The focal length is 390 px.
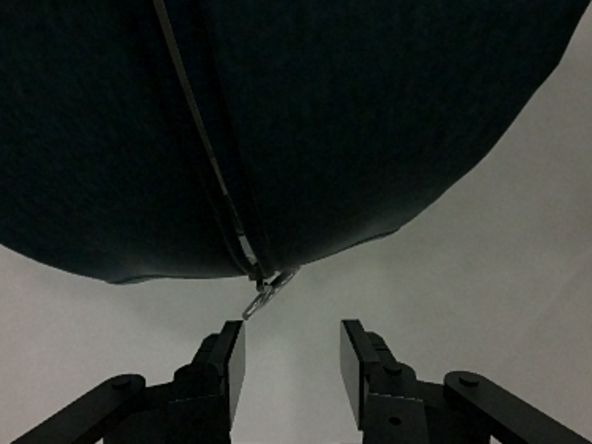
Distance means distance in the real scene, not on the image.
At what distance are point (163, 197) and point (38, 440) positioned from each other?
58mm

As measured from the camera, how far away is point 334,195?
67 mm

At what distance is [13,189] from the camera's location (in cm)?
7.0

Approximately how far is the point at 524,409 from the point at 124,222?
0.099 metres

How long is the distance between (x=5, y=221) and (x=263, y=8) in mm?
68

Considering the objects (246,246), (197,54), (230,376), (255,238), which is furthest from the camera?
(246,246)

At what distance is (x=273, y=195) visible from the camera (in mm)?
61

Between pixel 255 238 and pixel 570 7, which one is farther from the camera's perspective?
pixel 255 238

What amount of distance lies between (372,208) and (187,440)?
2.24 inches

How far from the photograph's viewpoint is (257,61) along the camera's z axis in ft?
0.147

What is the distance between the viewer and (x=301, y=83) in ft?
0.156

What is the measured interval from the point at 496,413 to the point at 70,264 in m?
0.109

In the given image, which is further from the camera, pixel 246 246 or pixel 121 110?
pixel 246 246

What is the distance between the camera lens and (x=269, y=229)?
69mm

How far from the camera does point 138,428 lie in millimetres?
98

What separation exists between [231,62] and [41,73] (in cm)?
3.3

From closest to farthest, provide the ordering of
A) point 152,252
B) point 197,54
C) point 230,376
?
point 197,54, point 152,252, point 230,376

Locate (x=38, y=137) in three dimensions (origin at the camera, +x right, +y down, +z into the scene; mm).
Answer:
(-42, -14, 63)

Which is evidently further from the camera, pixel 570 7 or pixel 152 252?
pixel 152 252

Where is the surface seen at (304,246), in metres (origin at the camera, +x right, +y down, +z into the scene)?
(0.002, 0.005, 0.083)

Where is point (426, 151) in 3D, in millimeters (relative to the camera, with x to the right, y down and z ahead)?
(21, -12, 64)

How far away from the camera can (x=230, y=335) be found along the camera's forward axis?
134 mm

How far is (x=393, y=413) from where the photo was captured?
8.1 cm
